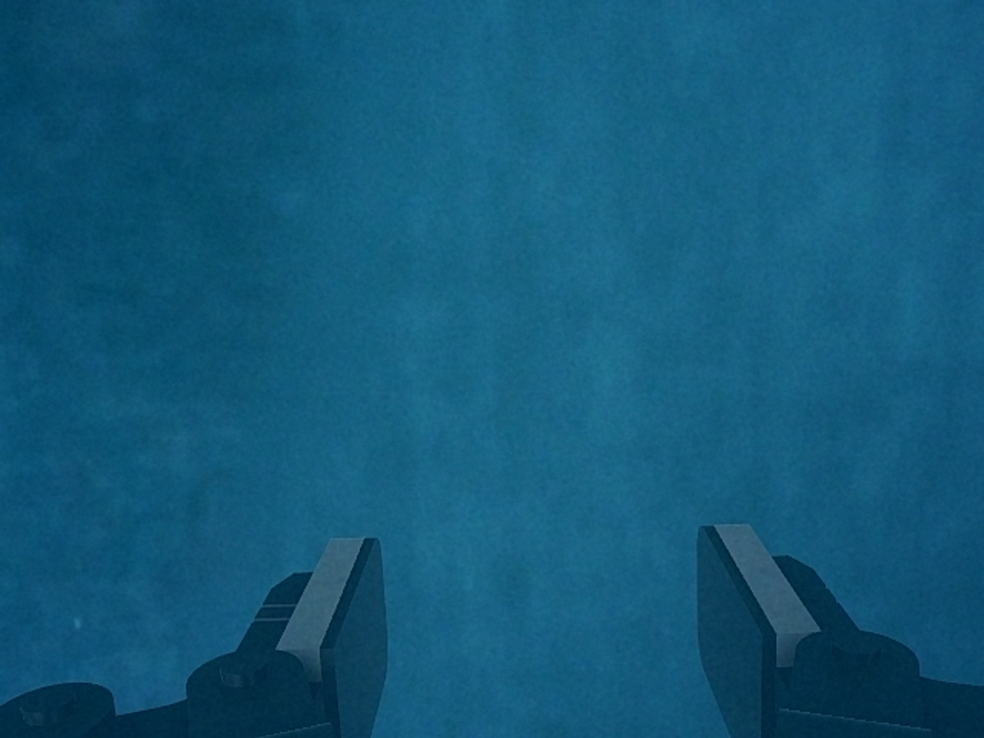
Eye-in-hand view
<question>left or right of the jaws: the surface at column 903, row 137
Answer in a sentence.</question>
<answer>To line up with the surface at column 903, row 137, the gripper must shift right.</answer>
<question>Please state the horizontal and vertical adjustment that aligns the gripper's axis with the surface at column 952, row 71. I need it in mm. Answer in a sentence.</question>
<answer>The sideways and vertical offset from the gripper's axis to the surface at column 952, row 71 is 119 millimeters right and 85 millimeters up.</answer>
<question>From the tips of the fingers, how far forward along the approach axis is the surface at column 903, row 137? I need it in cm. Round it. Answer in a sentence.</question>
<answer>The forward offset of the surface at column 903, row 137 from the gripper's fingertips along the gripper's pointing direction is 16 centimeters.</answer>
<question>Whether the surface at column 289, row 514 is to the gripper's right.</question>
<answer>No</answer>
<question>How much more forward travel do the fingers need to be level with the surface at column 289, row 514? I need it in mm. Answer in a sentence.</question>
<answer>To be level with the surface at column 289, row 514, the gripper must still advance 174 millimeters.</answer>
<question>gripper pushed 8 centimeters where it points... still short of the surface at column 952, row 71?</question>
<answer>Yes</answer>
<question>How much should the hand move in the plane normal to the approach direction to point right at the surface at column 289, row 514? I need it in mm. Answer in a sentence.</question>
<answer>The sideways and vertical offset from the gripper's axis to the surface at column 289, row 514 is 75 millimeters left and 51 millimeters down.</answer>
